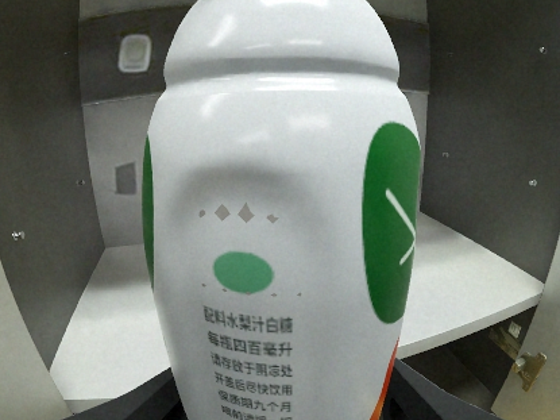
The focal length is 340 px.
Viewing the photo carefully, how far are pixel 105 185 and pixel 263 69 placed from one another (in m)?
0.449

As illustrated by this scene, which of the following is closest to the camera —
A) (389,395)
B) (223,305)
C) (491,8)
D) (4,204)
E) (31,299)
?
(223,305)

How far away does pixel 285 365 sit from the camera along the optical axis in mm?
53

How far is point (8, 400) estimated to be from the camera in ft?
0.401

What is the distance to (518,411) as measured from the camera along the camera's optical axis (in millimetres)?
305

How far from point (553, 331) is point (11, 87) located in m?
0.575

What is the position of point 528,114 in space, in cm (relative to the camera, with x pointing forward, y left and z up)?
(31.6, -29.4, 11.8)

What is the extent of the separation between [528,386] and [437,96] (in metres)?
0.440

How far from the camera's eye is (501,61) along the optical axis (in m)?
0.340

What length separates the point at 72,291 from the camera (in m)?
0.305

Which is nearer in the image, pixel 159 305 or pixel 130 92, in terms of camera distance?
pixel 159 305

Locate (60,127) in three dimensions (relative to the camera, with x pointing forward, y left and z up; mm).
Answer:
(310, 240, 93)

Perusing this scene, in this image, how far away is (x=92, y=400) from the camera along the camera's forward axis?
194mm

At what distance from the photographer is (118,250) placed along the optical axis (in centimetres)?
44.3

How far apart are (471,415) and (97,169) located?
0.475 m

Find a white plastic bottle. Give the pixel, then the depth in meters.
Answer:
(317, 241), 0.047 meters

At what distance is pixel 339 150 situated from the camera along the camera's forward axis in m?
0.045

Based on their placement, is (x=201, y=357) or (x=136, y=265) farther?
(x=136, y=265)
